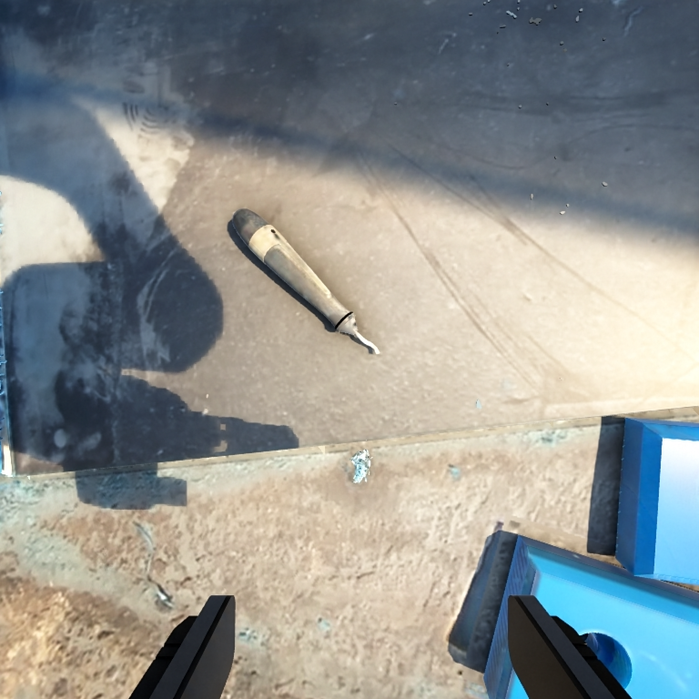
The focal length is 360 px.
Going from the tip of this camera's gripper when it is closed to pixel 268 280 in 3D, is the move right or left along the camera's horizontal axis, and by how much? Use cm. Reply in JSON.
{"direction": "left", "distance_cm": 7.3}

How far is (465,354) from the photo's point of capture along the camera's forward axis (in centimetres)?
26.7

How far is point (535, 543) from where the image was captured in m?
0.274

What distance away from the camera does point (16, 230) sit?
0.330 meters

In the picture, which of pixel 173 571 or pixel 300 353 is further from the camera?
pixel 173 571

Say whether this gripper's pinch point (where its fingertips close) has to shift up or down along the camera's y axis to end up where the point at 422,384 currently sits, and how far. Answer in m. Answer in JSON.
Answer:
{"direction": "up", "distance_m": 0.059}

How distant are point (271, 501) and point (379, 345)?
17.1 centimetres

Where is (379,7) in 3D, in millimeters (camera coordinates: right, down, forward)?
(23, -266, 278)

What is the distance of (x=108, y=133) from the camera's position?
0.315 metres

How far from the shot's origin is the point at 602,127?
0.827 feet

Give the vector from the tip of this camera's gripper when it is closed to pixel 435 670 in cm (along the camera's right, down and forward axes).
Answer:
(6.4, 17.8, 17.6)

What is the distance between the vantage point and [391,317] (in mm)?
275

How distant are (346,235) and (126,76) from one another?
0.805 feet

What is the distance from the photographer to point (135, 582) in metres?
0.336

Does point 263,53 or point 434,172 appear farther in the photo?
point 263,53

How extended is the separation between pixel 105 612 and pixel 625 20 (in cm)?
63.9

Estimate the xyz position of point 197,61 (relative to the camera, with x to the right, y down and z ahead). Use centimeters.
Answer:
(-12.9, -24.4, 30.2)

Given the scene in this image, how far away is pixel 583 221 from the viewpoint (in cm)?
25.4

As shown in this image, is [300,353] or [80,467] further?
[80,467]

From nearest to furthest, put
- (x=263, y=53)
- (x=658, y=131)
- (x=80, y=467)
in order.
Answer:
(x=658, y=131), (x=263, y=53), (x=80, y=467)

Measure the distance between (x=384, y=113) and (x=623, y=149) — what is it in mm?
172

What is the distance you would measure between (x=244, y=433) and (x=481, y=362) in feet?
0.644

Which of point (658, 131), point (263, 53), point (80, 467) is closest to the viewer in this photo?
point (658, 131)

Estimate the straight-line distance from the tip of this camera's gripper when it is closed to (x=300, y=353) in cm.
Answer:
19.4

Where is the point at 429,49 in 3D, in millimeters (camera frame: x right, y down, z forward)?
(61, -229, 272)

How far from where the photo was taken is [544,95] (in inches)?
10.17

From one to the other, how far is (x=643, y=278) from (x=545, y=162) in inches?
4.19
